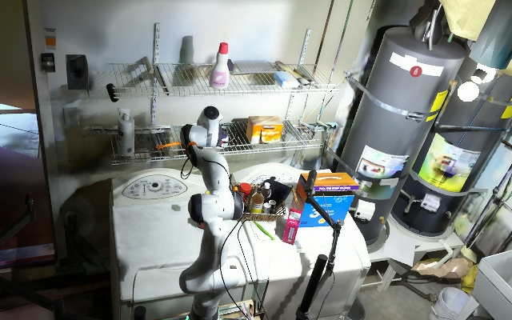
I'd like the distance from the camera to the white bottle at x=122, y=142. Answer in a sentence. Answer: Along the camera's viewing axis, the white bottle at x=122, y=142 is 7.4 feet out.
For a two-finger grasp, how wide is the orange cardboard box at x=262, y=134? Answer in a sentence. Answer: Edge to edge, the orange cardboard box at x=262, y=134 spans 0.7 feet.
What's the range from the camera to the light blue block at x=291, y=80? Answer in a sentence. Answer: Measured from the camera, the light blue block at x=291, y=80 is 7.9 feet away.
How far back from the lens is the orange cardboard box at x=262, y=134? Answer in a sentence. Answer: The orange cardboard box at x=262, y=134 has a depth from the camera of 8.4 feet.
